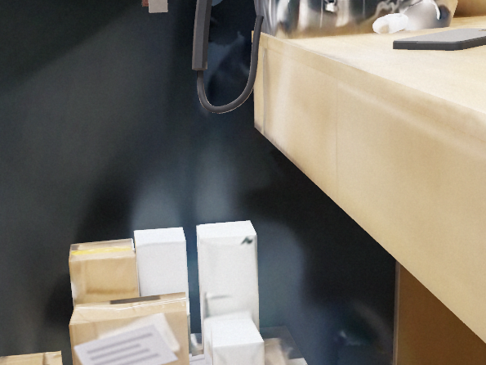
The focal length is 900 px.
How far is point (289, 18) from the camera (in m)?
1.259
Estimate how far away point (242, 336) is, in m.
1.452
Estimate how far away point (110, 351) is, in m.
1.394
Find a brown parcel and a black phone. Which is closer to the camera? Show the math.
Brown parcel: at (135, 344), depth ≈ 139.8 cm
Black phone: at (431, 40), depth ≈ 102.2 cm
Depths: 102.2 < 139.8
Closer: black phone
